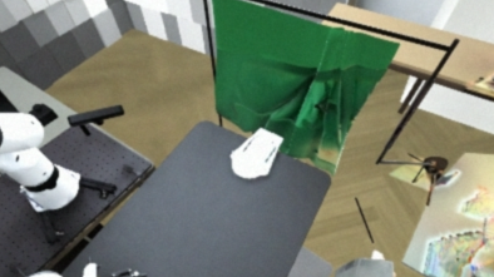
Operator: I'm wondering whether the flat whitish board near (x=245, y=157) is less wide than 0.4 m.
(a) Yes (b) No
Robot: a
